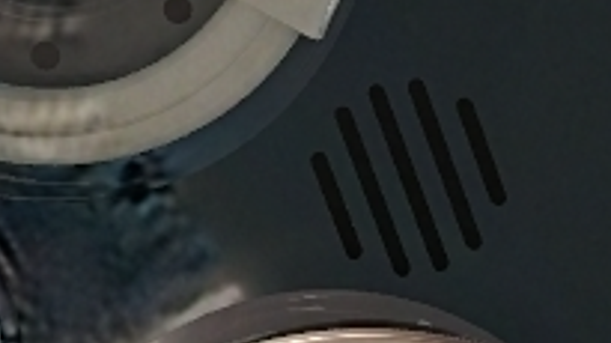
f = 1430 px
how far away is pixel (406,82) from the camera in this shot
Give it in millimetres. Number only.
206
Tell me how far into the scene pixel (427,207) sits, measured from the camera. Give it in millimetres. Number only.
208
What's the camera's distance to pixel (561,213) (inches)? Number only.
8.2
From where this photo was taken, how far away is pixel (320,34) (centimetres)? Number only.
19.7
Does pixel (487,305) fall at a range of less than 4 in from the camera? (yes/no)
No.
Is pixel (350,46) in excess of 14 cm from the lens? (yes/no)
Yes.
